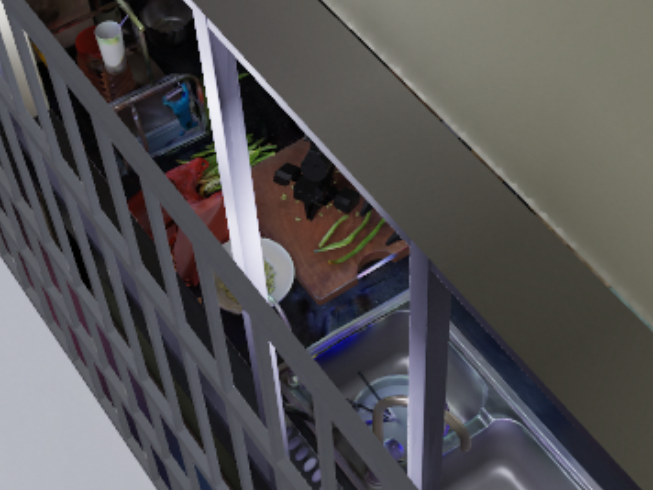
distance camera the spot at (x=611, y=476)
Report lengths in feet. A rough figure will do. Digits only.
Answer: 9
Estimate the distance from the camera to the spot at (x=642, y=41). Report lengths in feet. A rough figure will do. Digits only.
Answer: 3
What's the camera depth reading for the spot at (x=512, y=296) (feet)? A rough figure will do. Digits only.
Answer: 4
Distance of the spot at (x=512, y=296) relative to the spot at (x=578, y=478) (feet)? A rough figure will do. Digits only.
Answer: 5
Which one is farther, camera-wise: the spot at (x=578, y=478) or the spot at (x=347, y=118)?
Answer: spot at (x=578, y=478)
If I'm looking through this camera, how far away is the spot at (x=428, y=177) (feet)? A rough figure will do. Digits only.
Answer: 4
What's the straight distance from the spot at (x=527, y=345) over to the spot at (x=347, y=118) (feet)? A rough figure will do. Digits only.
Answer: 1
